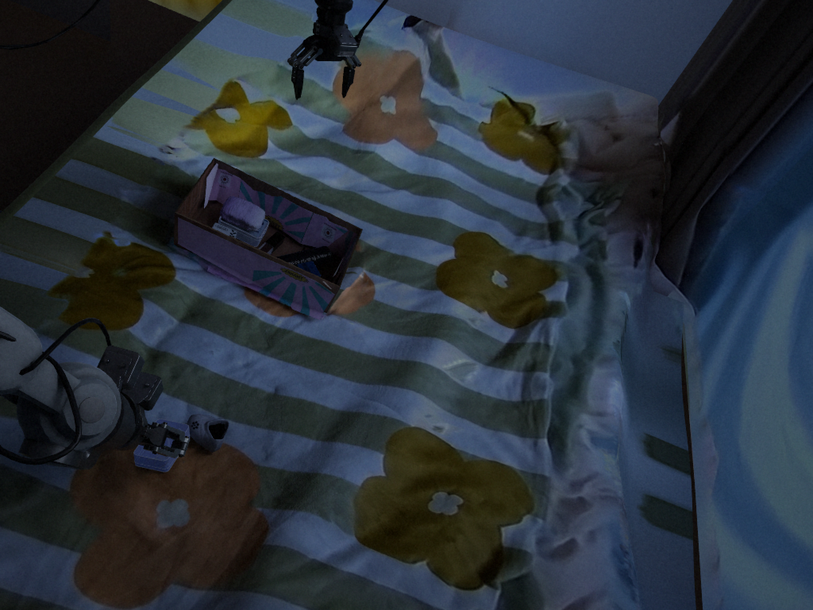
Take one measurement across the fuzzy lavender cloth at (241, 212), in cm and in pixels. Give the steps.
Real size ≈ 8.0 cm
Endpoints: (223, 205), (262, 221)
Size in pixels = √((262 − 223)² + (221 − 205)²) = 42 px
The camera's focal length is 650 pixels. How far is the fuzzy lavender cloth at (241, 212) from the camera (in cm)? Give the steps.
Depth = focal length × real size / size in pixels = 650 × 8.0 / 42 = 123.8 cm
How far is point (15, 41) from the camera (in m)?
2.263
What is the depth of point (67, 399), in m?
0.641
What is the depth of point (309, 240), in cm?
134.0
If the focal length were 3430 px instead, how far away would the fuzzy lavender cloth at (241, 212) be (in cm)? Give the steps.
Depth = focal length × real size / size in pixels = 3430 × 8.0 / 42 = 653.3 cm
